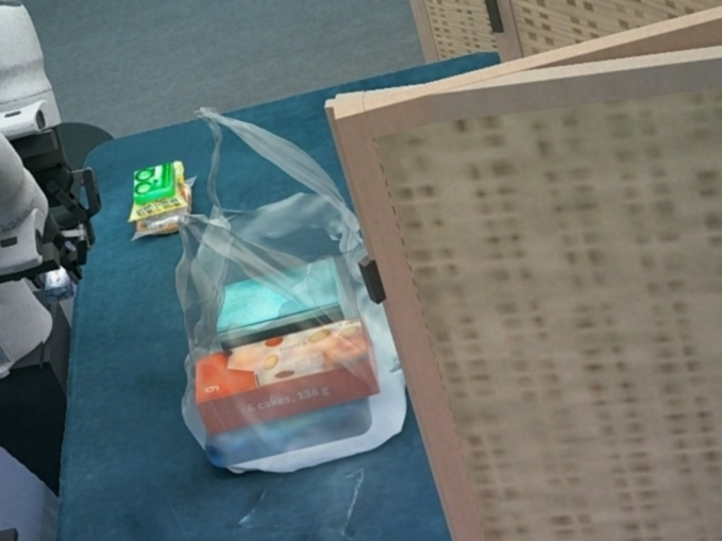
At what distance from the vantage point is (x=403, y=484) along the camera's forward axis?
295.8cm

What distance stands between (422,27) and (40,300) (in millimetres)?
1173

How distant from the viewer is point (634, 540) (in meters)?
2.233

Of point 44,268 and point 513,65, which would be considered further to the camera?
point 44,268

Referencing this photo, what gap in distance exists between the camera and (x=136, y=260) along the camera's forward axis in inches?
136.50

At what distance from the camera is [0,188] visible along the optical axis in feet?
8.789

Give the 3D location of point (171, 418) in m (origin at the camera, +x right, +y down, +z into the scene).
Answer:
(-0.265, 0.207, 3.174)

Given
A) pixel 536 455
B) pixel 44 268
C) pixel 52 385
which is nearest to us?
pixel 536 455

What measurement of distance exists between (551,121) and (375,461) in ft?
3.813

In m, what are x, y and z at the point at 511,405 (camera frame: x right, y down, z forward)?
(0.143, 0.127, 2.136)

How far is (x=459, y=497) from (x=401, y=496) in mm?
744

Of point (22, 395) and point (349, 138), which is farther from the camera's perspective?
point (22, 395)

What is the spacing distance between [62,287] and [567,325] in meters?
1.028

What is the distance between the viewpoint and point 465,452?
2186 mm

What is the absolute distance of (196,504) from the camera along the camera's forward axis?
9.943 ft

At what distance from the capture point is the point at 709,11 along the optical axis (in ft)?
6.216

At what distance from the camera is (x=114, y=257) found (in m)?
3.488

